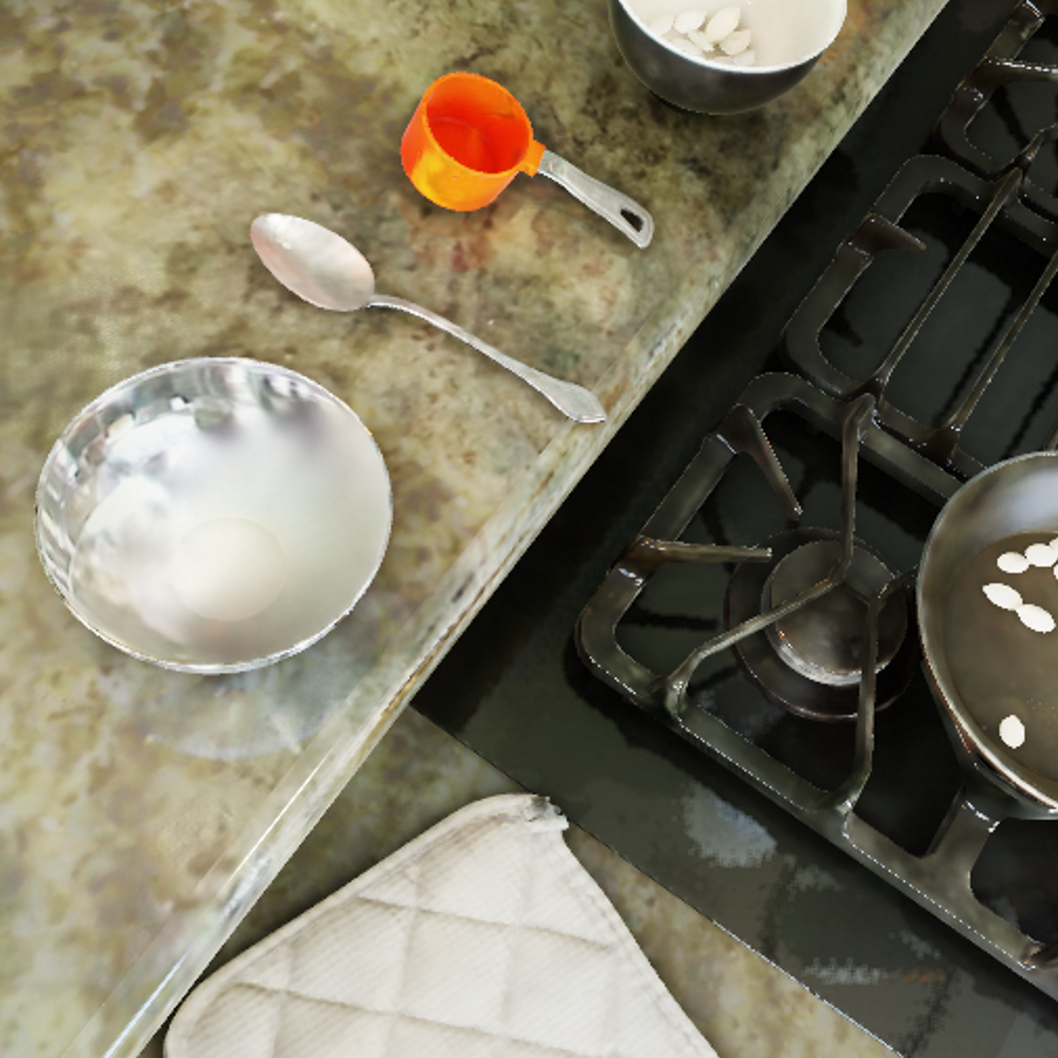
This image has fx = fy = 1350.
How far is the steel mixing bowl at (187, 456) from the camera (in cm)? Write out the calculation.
Actual span ≈ 12.1 cm
Edge pixels: (73, 419), (353, 606)
Apparent span = √((353 - 73)² + (606 - 419)²) = 337 px
Depth = focal length · actual span / apparent span = 1350 · 12.1 / 337 = 48.5 cm
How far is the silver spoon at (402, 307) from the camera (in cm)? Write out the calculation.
Actual span ≈ 17.0 cm
Edge pixels: (251, 232), (601, 407)
Apparent span = √((601 - 251)² + (407 - 232)²) = 391 px
Depth = focal length · actual span / apparent span = 1350 · 17.0 / 391 = 58.7 cm
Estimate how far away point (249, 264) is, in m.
0.593
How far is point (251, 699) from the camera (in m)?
0.514
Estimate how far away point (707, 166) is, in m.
0.661
